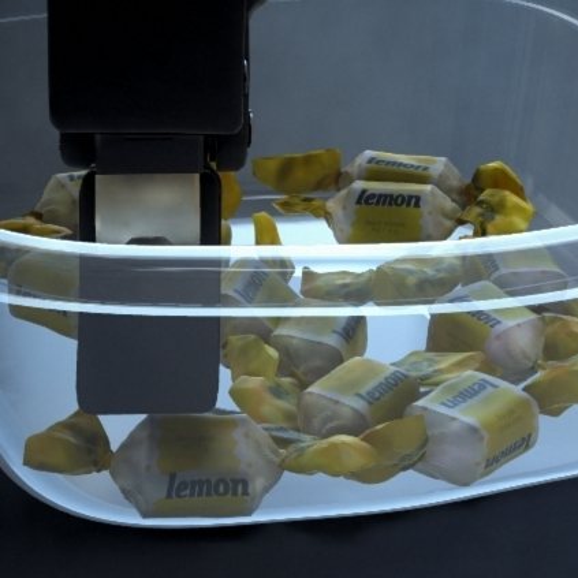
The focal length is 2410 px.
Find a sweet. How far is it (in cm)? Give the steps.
Position in the image: (361, 208)
Opposite edges: (283, 214), (531, 207)
Size in pixels = √((531 − 283)² + (214 − 207)²) = 248 px
Actual size ≈ 5.0 cm
Depth = focal length × actual size ÷ size in pixels = 2410 × 5.0 ÷ 248 = 48.6 cm
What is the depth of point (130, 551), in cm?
38.0
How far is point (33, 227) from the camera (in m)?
0.461
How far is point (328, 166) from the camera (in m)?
0.489
